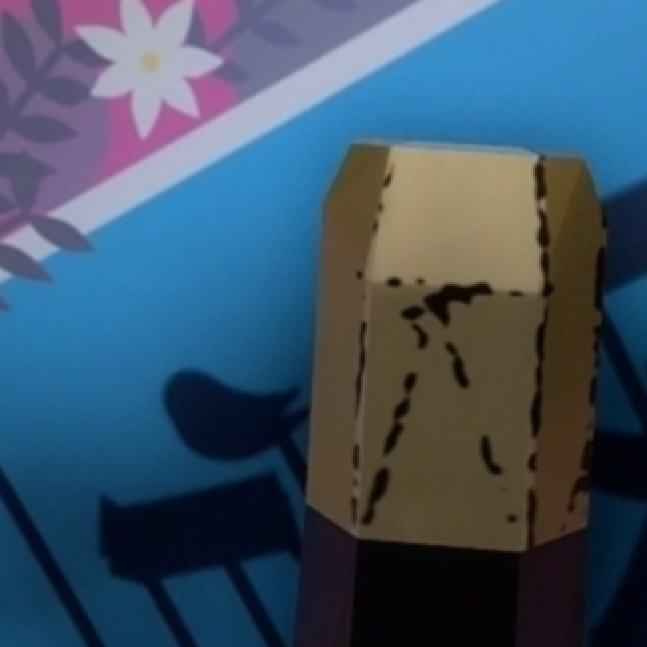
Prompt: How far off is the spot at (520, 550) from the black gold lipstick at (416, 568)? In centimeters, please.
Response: They're about 0.7 centimeters apart.

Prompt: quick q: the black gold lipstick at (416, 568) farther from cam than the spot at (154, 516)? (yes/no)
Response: No

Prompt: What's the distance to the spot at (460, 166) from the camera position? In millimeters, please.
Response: Somewhere near 93 millimeters.

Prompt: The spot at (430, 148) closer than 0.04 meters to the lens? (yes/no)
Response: No

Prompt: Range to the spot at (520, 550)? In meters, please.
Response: Estimated at 0.093 meters.

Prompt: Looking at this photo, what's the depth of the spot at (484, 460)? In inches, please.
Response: Somewhere near 3.6 inches.

